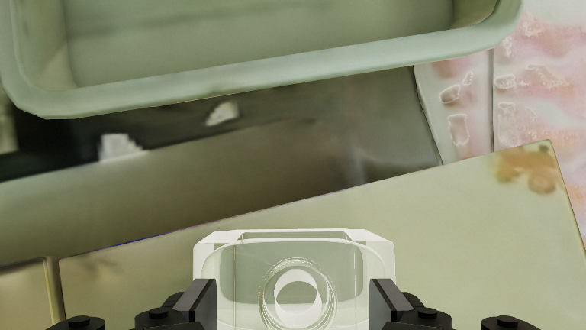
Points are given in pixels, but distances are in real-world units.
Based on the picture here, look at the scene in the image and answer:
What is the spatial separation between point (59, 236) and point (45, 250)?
19 millimetres

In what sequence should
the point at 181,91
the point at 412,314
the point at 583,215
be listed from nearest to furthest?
the point at 412,314, the point at 181,91, the point at 583,215

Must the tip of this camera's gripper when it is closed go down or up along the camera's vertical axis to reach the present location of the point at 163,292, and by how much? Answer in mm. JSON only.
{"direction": "down", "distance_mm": 36}

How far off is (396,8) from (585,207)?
261mm

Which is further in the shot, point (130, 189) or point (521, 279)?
point (130, 189)

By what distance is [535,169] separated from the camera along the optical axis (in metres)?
0.365

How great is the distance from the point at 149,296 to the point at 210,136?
196 millimetres

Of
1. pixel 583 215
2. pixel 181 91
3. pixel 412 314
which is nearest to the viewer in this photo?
pixel 412 314

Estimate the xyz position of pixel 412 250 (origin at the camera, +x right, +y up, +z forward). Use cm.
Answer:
(8.2, -5.9, 35.6)

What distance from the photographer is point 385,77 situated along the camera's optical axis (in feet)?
1.673

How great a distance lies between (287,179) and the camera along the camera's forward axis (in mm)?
500

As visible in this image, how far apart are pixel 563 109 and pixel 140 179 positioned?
41.1cm

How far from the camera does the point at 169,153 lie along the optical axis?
505mm

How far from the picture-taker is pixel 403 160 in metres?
0.500

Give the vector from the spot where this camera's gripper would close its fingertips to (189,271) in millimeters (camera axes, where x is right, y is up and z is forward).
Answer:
(-70, -23, 175)

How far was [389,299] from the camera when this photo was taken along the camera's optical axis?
0.151 m

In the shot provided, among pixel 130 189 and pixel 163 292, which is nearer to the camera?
pixel 163 292

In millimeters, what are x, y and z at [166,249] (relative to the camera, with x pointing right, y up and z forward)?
(-86, -57, 352)

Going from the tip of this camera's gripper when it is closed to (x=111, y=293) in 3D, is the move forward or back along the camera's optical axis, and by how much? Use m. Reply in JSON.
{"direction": "forward", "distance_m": 0.172}

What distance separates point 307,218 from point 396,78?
21.6 cm

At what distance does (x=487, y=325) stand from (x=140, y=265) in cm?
27.1

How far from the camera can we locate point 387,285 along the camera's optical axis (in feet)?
0.546

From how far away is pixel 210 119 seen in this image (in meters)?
0.508

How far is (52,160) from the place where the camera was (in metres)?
0.506

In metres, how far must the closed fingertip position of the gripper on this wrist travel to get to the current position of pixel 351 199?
0.190

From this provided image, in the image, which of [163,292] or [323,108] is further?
[323,108]

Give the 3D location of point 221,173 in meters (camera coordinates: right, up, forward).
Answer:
(-0.069, -0.008, 0.501)
